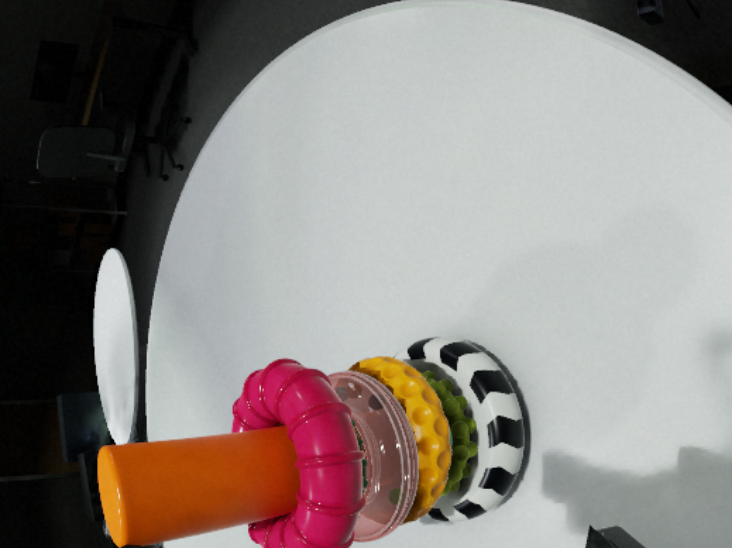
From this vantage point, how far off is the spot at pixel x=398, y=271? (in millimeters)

Roughly 325 millimeters

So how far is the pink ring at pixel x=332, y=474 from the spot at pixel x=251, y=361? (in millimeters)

Roughly 314 millimeters

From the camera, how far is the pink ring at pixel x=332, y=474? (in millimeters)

Roughly 176 millimeters

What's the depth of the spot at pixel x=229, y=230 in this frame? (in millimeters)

Roughly 518 millimeters

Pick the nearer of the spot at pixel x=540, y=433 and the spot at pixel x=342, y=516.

The spot at pixel x=342, y=516

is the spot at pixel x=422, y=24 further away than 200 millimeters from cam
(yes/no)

Yes

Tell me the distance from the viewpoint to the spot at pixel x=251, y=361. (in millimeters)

Roughly 474 millimeters

